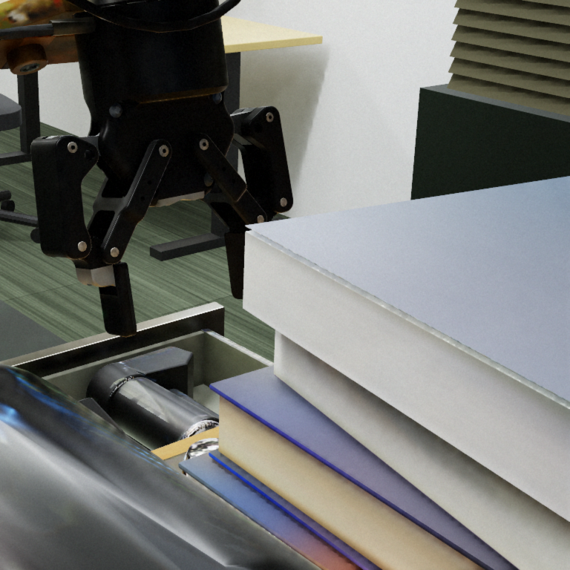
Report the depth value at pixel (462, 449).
12.0 inches
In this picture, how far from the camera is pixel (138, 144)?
21.8 inches
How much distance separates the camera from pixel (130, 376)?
40.9 inches
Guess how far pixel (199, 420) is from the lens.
38.1 inches
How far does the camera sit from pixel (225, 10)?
21.3 inches
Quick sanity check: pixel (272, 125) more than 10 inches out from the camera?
yes
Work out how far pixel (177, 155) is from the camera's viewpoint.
22.4 inches
